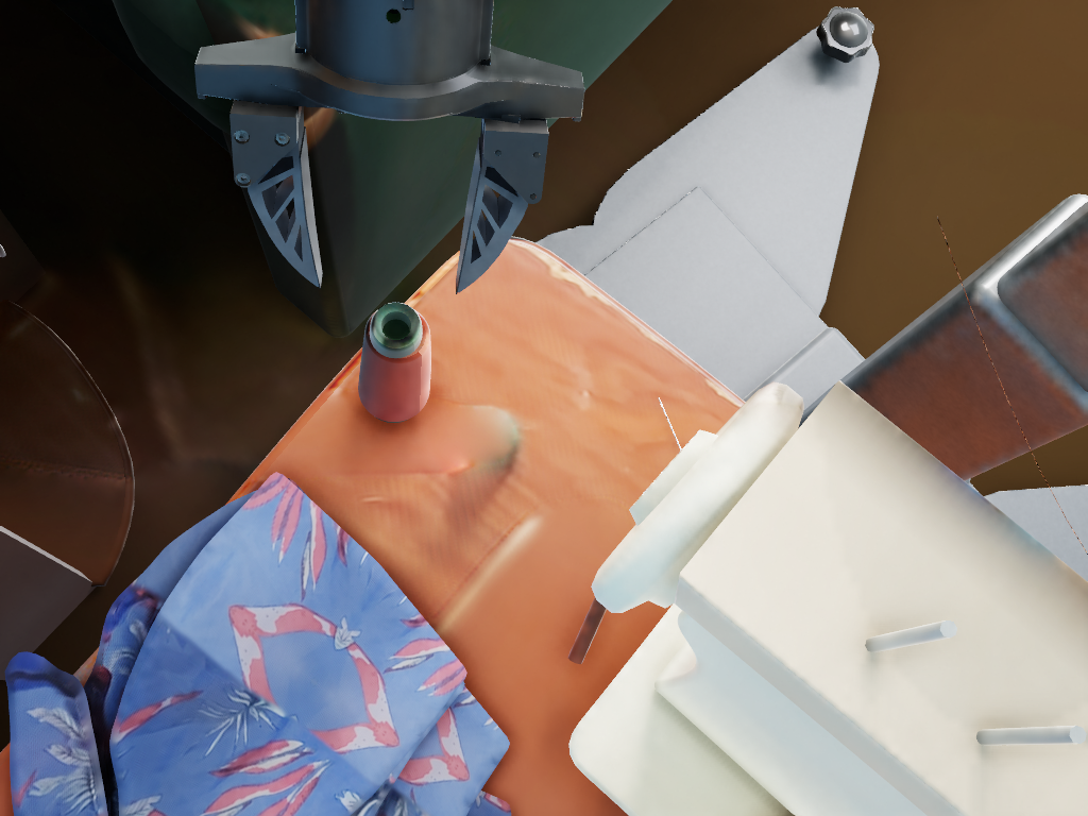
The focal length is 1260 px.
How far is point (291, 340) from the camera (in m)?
1.388
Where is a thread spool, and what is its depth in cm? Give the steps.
Location: (404, 362)
Edge pixels: (361, 360), (431, 364)
Apparent size = √((431 - 361)² + (364 - 360)²) = 70 px
Actual size ≈ 3.2 cm
Depth = focal length × actual size / apparent size = 1260 × 3.2 / 70 = 57.6 cm
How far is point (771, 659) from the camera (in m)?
0.389
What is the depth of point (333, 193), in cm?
102.1
